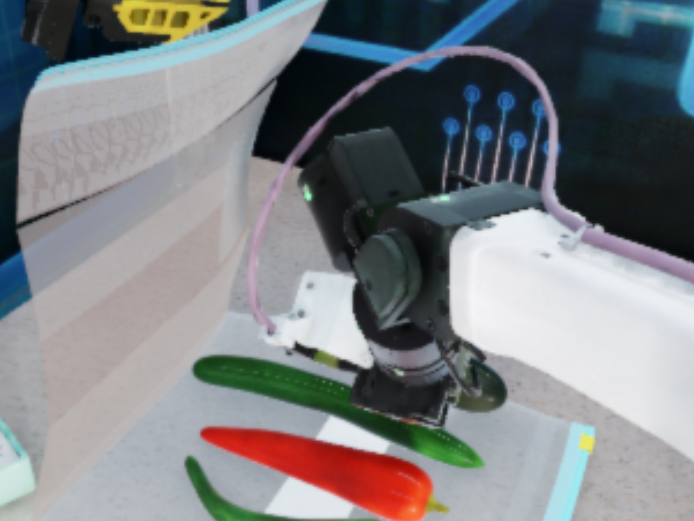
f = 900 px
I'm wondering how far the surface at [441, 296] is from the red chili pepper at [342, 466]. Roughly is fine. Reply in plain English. The estimated distance from the surface at [441, 296] to the red chili pepper at [342, 466] is 24 cm.
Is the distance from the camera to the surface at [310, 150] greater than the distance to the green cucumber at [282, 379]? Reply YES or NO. YES
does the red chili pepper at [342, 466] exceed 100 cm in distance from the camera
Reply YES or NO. NO
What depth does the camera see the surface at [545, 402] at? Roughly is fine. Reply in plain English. The z-distance from the camera to the surface at [545, 402] is 71 cm.
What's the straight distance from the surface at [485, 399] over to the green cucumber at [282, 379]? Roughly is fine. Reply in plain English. The surface at [485, 399] and the green cucumber at [282, 379] sit about 15 cm from each other.
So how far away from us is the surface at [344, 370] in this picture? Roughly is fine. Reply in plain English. Looking through the camera, the surface at [344, 370] is about 70 cm away.
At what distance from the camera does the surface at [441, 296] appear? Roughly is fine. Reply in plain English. The distance from the camera to the surface at [441, 296] is 41 cm.
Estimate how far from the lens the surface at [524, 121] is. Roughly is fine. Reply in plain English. The surface at [524, 121] appears at a camera distance of 93 cm.
